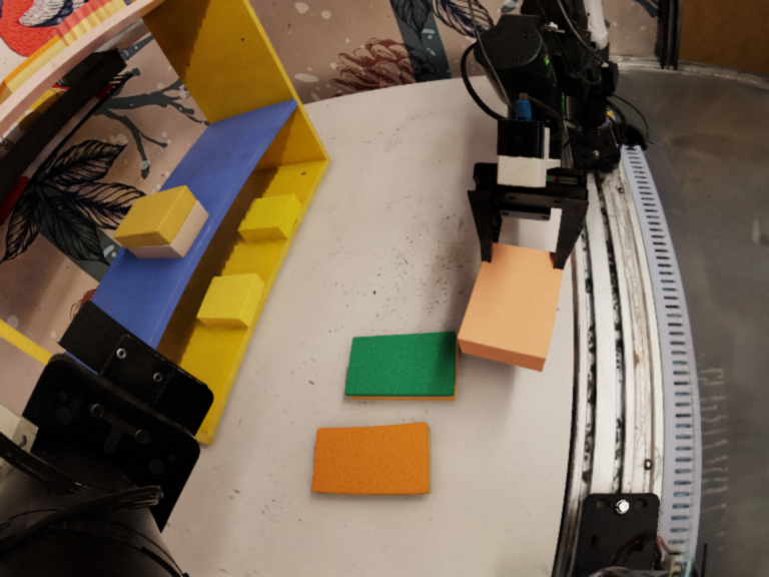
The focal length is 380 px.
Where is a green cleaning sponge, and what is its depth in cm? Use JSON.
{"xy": [403, 357], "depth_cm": 38.9}
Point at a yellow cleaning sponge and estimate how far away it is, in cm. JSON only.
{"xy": [226, 302], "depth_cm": 49.2}
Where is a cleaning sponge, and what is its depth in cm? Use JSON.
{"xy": [187, 228], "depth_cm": 40.1}
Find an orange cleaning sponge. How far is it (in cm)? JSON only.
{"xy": [408, 467], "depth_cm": 32.5}
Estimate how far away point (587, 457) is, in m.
0.302
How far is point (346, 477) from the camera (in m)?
0.335
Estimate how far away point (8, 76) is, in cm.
17.7
